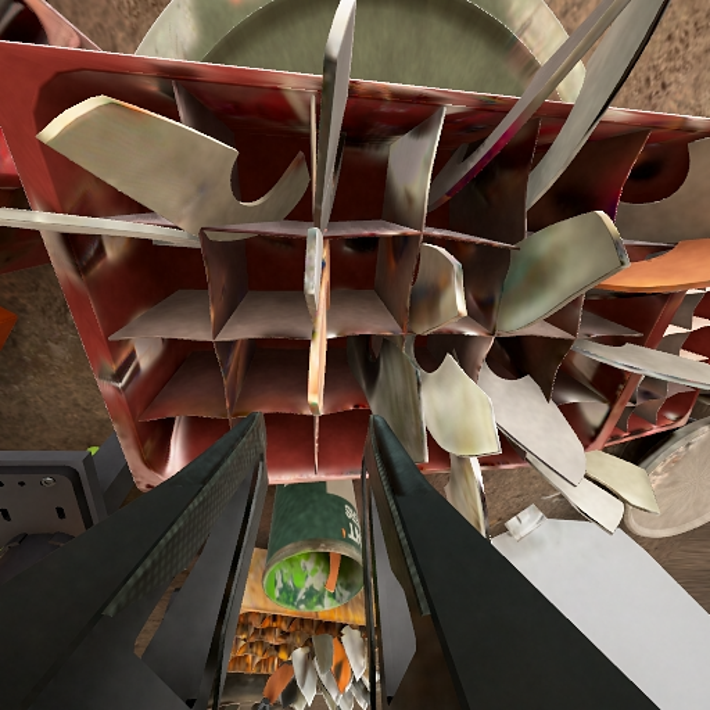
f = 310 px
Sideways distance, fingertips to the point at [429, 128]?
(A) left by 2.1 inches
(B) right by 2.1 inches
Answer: B
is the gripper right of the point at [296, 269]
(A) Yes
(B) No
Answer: A
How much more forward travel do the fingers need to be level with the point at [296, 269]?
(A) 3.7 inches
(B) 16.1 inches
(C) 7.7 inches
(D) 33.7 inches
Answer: C
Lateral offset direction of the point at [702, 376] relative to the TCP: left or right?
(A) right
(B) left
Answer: A
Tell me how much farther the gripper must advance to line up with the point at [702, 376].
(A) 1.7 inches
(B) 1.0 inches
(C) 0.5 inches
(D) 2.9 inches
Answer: D
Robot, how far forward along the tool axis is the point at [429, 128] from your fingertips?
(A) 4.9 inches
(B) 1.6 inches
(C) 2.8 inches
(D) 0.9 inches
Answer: A
